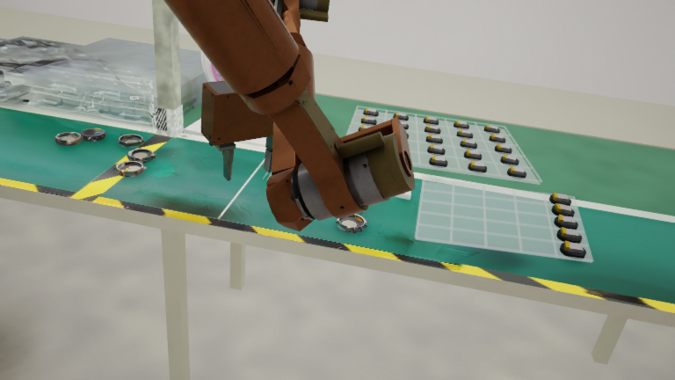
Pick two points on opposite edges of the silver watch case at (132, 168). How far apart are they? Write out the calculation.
Real size: about 5.3 cm
Edges: (113, 168), (143, 168)
Apparent size = 143 - 113 = 30 px
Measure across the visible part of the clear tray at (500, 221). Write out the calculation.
Real size: about 29.7 cm
Edges: (418, 207), (584, 229)
Apparent size = sqrt((584 - 418)^2 + (229 - 207)^2) = 167 px
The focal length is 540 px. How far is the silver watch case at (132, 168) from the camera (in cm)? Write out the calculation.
Distance = focal length * real size / apparent size = 540 * 5.3 / 30 = 95.4 cm
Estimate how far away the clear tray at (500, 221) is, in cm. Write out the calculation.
Distance = focal length * real size / apparent size = 540 * 29.7 / 167 = 96.0 cm
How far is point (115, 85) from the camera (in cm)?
117.1
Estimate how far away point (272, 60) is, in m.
0.414
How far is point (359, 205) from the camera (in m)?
0.524
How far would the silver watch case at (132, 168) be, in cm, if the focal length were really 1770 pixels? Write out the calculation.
Distance = focal length * real size / apparent size = 1770 * 5.3 / 30 = 312.7 cm
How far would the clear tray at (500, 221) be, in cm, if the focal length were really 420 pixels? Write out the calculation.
Distance = focal length * real size / apparent size = 420 * 29.7 / 167 = 74.7 cm
